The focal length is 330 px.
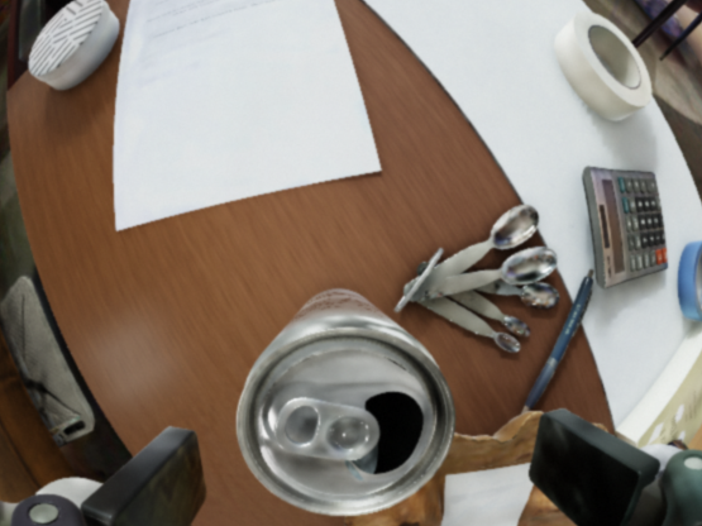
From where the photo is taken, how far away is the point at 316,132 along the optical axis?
0.227 meters

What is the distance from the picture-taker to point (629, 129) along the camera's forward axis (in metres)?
0.245

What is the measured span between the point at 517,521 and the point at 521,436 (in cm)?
13.8

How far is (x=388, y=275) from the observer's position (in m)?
0.228

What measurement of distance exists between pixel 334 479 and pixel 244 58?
0.286 m

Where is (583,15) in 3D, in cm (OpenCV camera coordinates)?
(24.2, -24.5, 20.5)

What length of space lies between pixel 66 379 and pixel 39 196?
64.7 cm

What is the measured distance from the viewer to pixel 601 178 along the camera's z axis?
0.217 metres

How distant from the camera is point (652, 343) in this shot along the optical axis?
9.48 inches

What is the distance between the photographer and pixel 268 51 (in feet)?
0.747

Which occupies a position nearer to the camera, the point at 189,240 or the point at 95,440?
the point at 189,240

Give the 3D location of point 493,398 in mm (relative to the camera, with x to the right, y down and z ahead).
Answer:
(115, 108, 230)

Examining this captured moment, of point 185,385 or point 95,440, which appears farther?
point 95,440

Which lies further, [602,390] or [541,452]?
[602,390]

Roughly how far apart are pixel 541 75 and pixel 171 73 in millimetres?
340

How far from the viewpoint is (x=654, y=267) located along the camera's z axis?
0.750ft

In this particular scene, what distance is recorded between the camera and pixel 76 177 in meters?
0.216
